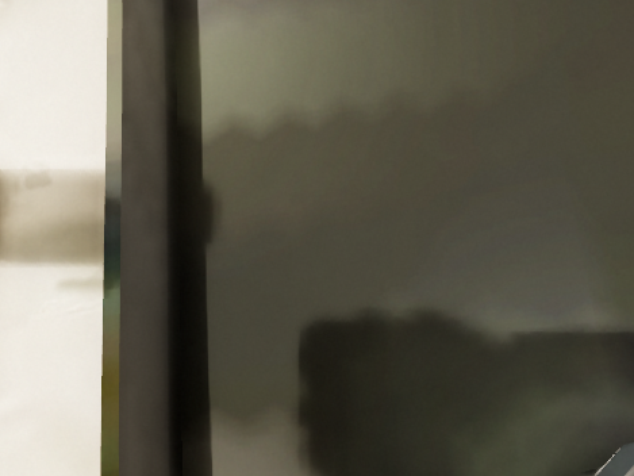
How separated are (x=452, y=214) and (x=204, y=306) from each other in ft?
0.202

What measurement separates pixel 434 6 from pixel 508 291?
78 millimetres

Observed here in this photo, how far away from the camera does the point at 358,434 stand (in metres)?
0.236

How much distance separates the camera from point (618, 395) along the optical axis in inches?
9.27

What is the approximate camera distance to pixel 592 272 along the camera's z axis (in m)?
0.246

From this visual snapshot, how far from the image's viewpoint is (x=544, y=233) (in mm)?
250

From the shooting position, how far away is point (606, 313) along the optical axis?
242 millimetres

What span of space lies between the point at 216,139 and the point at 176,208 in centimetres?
2.1

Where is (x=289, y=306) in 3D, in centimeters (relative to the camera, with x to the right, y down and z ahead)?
(-0.6, 1.6, 24.8)

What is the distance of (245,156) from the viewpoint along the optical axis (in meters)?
0.264

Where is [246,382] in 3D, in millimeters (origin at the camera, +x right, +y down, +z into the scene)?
(-16, 32, 242)

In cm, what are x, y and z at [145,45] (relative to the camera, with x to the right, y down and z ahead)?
(-4.1, -4.6, 25.2)

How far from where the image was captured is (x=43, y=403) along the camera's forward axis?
250mm

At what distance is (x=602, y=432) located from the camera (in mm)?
233

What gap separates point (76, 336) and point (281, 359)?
5.2cm

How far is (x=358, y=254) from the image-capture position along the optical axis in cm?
25.2

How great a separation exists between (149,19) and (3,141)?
54 millimetres
